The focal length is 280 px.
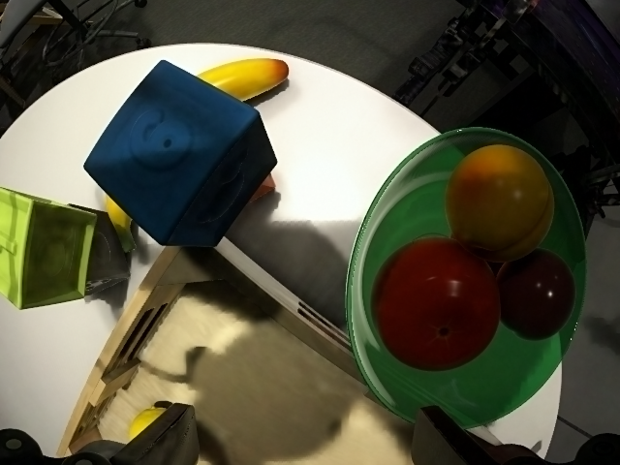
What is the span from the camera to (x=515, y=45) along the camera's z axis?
16.4 centimetres

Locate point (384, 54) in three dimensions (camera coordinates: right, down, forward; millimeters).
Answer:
(310, -744, 973)

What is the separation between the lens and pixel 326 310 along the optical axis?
18.7 centimetres

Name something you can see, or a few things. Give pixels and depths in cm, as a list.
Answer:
- blue block (158, 175): 8.4 cm
- swivel chair (81, 28): 76.1 cm
- yellow orange fruit (500, 202): 9.5 cm
- red fruit (449, 286): 11.2 cm

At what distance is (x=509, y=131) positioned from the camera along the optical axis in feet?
1.108

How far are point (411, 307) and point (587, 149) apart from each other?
0.330m

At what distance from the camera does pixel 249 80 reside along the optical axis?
0.170 m

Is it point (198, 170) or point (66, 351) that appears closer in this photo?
point (198, 170)

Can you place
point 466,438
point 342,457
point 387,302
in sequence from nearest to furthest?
1. point 466,438
2. point 387,302
3. point 342,457

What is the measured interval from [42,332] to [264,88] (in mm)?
323

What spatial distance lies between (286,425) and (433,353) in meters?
0.129

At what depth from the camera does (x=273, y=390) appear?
0.577ft

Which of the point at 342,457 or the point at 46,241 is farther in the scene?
the point at 342,457

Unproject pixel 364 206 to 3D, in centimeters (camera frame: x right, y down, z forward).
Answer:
(3.8, -1.8, 19.2)

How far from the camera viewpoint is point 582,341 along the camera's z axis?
0.644 metres

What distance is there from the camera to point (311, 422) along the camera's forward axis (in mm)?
174

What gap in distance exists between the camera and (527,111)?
11.03 inches

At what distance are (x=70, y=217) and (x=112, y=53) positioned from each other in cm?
155.6
